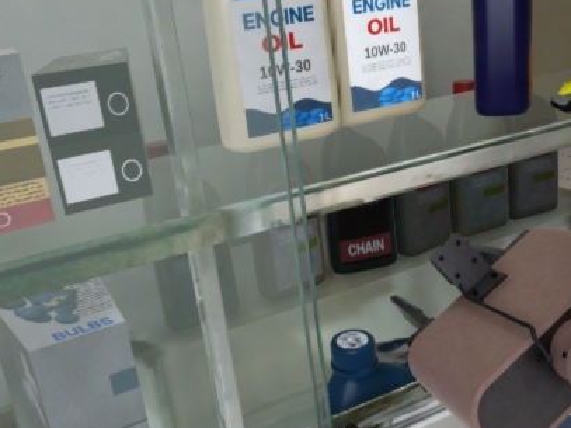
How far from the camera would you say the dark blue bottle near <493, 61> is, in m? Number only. 0.628
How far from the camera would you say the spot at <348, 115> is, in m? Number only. 0.689
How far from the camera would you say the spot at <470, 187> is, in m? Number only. 1.070
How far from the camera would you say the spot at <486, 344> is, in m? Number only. 0.373
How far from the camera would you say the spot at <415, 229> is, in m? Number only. 1.035
